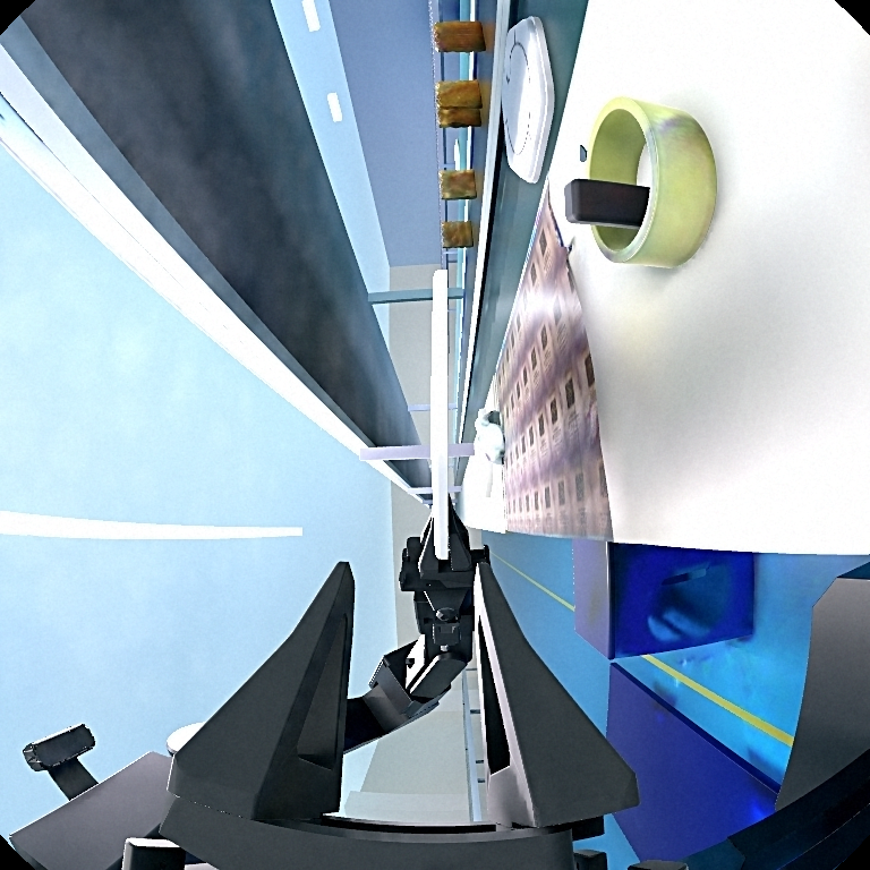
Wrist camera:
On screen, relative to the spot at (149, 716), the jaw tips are higher.
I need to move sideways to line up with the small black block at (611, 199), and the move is 3.6 inches right.
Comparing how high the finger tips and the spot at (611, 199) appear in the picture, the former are lower.
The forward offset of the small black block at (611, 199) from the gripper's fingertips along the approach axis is 5.2 inches.
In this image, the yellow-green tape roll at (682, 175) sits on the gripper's right.
